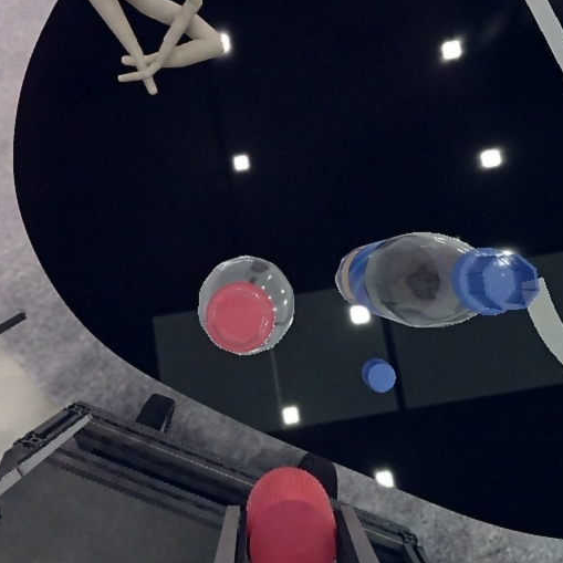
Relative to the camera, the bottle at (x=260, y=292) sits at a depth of 16 centimeters.
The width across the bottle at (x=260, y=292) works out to 6 centimeters.
